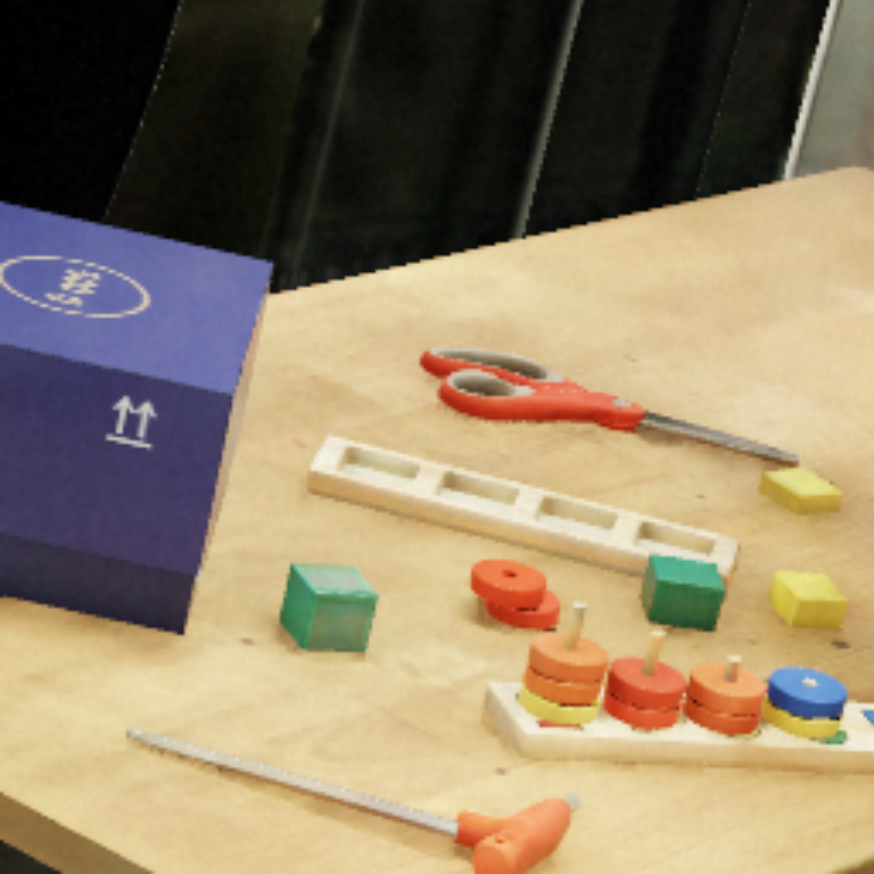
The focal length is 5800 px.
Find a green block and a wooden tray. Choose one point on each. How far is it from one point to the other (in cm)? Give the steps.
Green block: pixel (691, 605), depth ≈ 280.0 cm
Wooden tray: pixel (612, 547), depth ≈ 284.9 cm
Difference across the image ≈ 4.8 cm
Depth difference = 284.9 - 280.0 = 4.9 cm
Straight-line distance = sqrt(difference across the image^2 + depth difference^2) = sqrt(4.8^2 + 4.9^2) = 6.9 cm
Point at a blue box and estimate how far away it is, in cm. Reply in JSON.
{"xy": [158, 585], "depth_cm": 264.4}
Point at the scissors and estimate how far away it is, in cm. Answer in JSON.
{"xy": [479, 394], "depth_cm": 304.0}
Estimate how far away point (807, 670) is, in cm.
270.0
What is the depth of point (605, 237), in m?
3.348
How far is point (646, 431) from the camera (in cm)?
305.5
